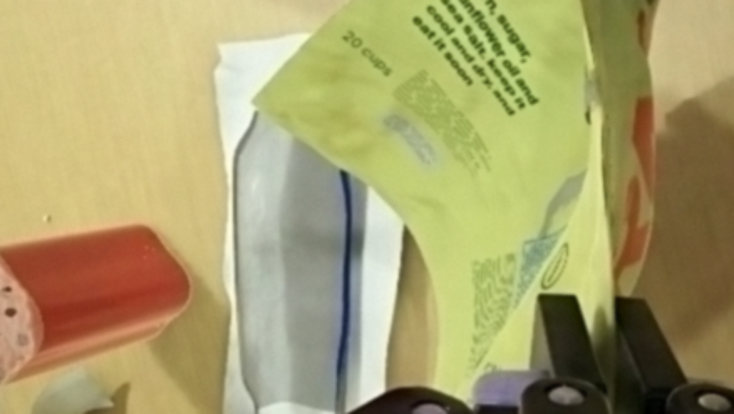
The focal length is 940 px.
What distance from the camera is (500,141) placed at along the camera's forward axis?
364mm

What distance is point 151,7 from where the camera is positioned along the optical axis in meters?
0.66

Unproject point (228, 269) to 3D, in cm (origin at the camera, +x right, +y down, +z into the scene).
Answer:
(-9.2, 4.2, 64.8)

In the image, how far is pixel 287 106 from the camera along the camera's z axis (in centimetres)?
44.6

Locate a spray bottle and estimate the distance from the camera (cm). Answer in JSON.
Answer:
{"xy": [24, 300], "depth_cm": 56.9}

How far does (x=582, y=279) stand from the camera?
201 mm

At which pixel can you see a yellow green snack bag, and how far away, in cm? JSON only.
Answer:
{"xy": [533, 62], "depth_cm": 32.6}

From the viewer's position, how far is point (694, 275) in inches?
18.61

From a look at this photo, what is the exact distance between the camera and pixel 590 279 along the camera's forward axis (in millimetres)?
186

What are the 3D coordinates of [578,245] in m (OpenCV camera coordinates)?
(0.049, 0.009, 0.213)

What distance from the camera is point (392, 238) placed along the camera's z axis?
1.838ft

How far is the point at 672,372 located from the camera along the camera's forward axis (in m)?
0.13

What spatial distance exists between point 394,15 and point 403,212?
0.14 metres
